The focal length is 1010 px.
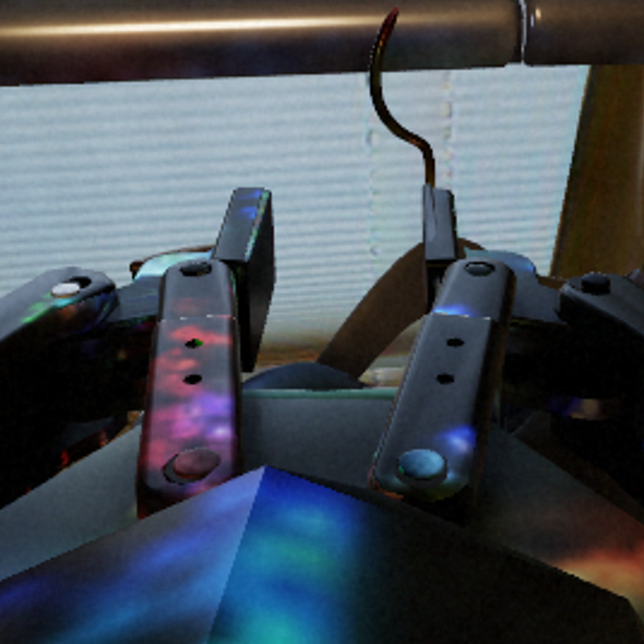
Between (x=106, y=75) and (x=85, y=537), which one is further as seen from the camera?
(x=106, y=75)

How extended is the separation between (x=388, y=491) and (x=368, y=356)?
0.171 metres

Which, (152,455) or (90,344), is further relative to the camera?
(90,344)

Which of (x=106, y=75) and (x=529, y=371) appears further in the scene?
(x=106, y=75)

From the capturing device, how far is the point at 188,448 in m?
0.118

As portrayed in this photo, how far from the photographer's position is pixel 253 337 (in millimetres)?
185

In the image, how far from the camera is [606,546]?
111mm

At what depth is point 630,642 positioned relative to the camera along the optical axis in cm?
8.2

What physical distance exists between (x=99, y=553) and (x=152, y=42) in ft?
0.528

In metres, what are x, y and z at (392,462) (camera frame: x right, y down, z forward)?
(0.008, 0.015, 0.115)

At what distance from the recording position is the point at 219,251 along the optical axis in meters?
0.179

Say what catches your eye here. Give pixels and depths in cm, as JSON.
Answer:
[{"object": "metal clothes rack", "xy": [66, 20], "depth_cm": 21.9}]

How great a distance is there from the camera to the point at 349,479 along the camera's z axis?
0.124 m

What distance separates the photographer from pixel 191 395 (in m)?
0.128

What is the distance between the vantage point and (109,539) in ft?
0.271

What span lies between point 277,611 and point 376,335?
21.1cm

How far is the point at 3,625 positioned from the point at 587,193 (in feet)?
3.873

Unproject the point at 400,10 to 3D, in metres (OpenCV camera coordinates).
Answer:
(0.017, -0.070, 0.219)
